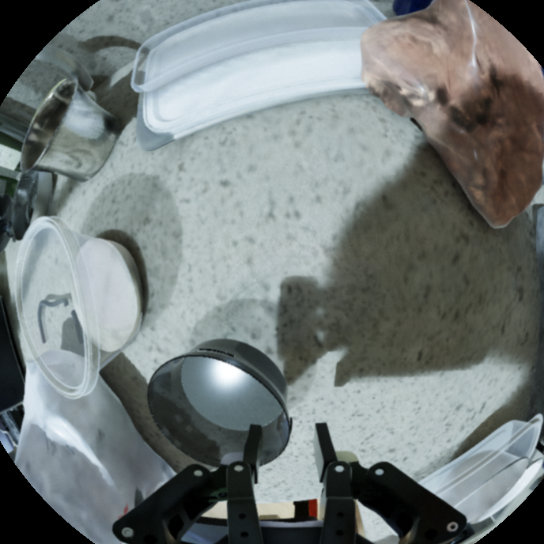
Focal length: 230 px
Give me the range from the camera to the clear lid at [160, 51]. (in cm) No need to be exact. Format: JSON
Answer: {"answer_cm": 15}
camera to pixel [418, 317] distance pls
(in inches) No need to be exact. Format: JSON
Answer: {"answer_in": 6}
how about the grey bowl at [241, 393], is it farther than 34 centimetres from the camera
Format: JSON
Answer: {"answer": false}
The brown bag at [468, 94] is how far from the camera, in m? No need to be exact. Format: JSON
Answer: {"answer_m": 0.08}
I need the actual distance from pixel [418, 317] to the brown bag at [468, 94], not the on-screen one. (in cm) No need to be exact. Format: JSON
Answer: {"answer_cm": 18}
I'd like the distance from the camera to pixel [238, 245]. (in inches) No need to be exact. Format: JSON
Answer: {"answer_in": 6}
